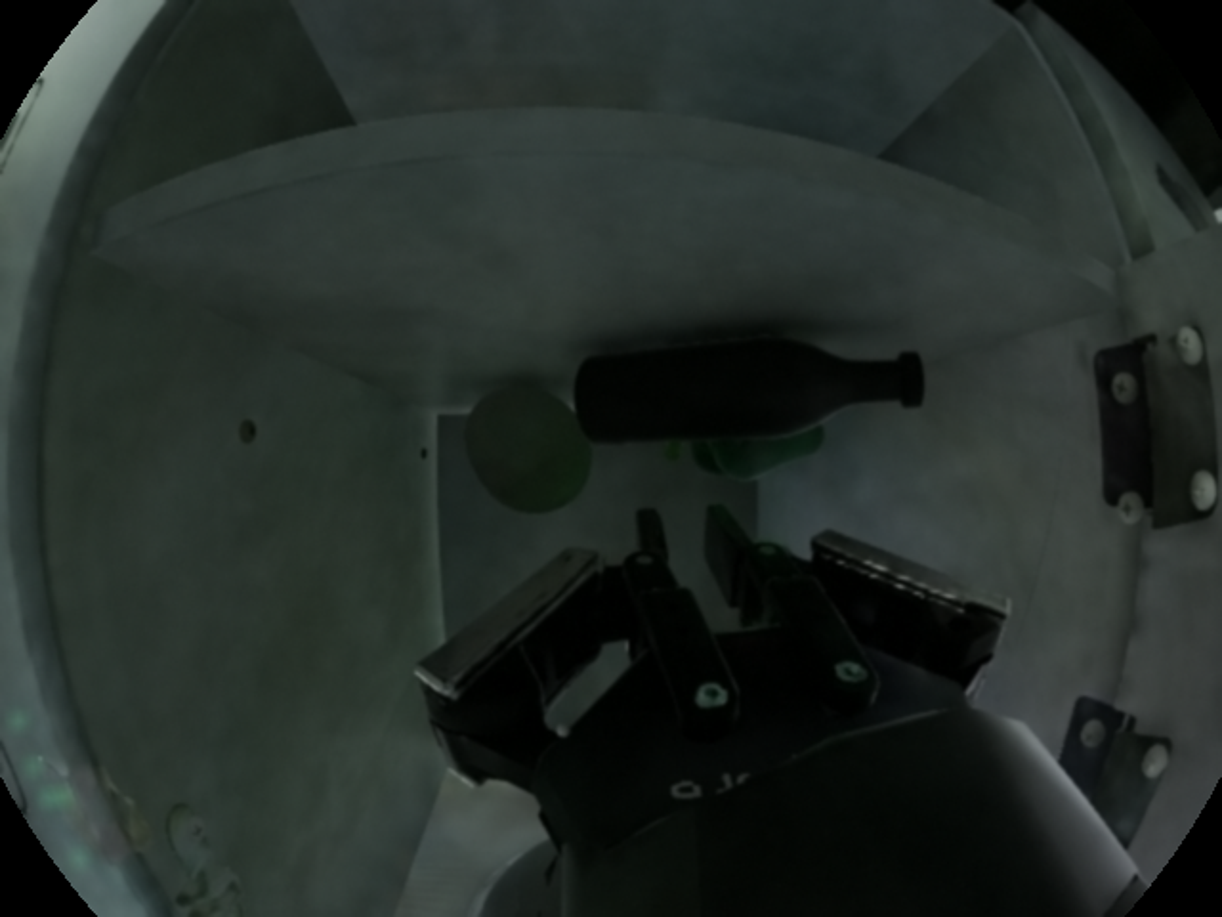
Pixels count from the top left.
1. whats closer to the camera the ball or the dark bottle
The dark bottle.
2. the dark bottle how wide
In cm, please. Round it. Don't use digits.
Three centimetres.
